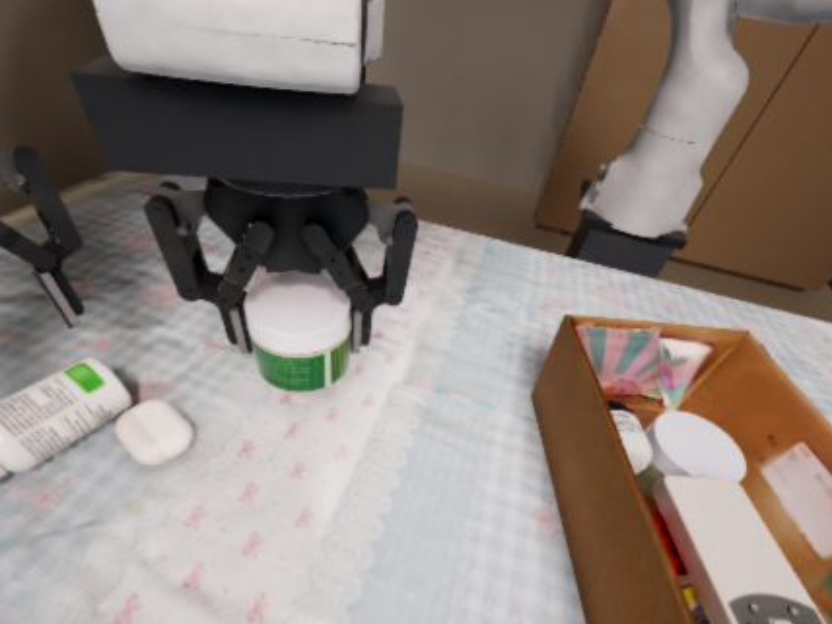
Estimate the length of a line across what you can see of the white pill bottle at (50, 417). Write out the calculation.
True span ≈ 4.9 cm
Edges: (33, 384), (65, 446)
Span in the image = √((65 - 33)² + (446 - 384)²) = 70 px
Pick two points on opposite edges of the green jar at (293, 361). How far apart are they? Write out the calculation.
True span ≈ 6.1 cm
Edges: (256, 362), (349, 361)
Span in the image = √((349 - 256)² + (362 - 361)²) = 93 px
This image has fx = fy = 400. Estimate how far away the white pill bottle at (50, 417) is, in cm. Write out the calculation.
Depth = focal length × true span / span in the image = 400 × 4.9 / 70 = 28.0 cm
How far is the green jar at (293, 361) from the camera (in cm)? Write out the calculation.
Depth = focal length × true span / span in the image = 400 × 6.1 / 93 = 26.2 cm
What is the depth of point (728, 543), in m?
0.236
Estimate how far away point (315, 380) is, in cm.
26.8
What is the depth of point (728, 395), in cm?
34.0
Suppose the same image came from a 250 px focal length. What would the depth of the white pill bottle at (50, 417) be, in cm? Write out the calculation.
Depth = focal length × true span / span in the image = 250 × 4.9 / 70 = 17.5 cm
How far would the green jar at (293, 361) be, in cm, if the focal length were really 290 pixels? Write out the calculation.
Depth = focal length × true span / span in the image = 290 × 6.1 / 93 = 19.0 cm
